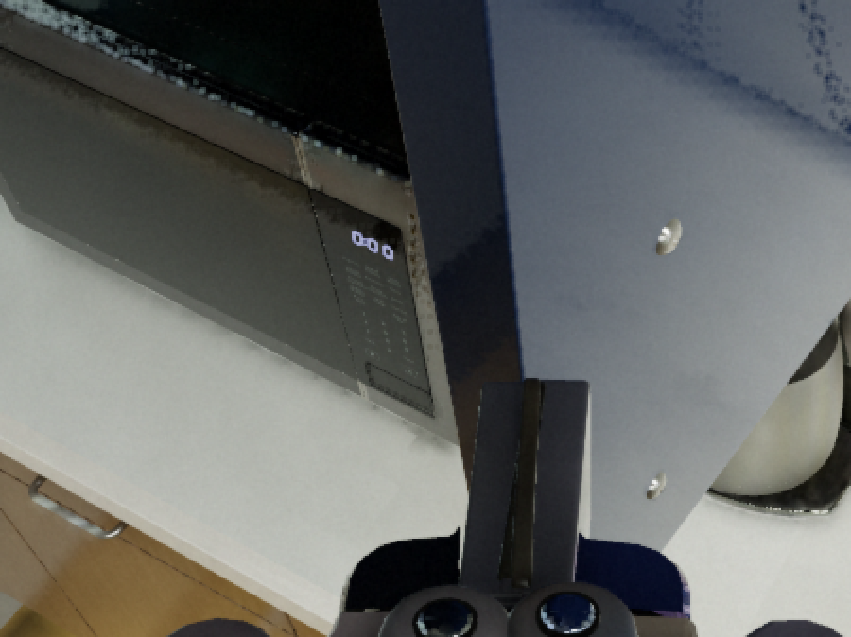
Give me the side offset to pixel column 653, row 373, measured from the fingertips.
2.0 cm right, more or less.
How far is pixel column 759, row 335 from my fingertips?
Pixel column 759, row 335 is 21.7 cm away.
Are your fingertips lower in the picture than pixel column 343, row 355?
Yes.
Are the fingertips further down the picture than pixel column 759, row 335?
Yes.
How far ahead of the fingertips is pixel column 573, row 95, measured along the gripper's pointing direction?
Close to 6.6 cm.
